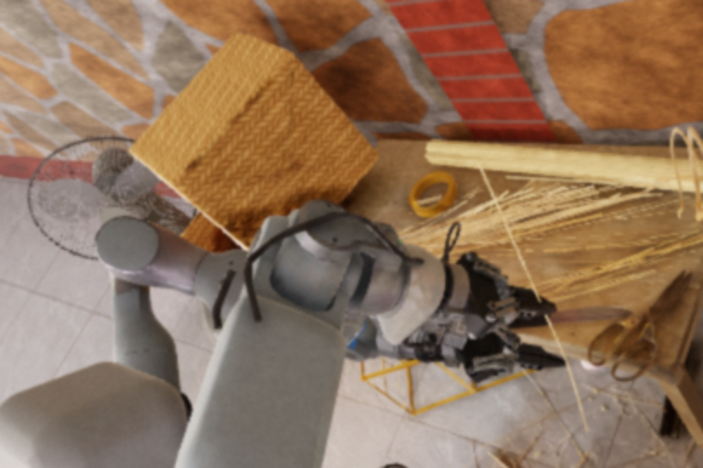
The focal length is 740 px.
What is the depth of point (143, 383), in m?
0.698
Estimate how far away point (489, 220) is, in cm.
140.0
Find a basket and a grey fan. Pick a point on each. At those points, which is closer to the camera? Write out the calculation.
Basket: at (253, 138), depth ≈ 136.6 cm
Grey fan: at (115, 180), depth ≈ 194.5 cm
Compare the depths: 136.6 < 194.5
Closer to the camera: basket
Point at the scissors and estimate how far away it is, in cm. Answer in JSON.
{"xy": [676, 291], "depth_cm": 112.7}
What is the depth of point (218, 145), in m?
1.332
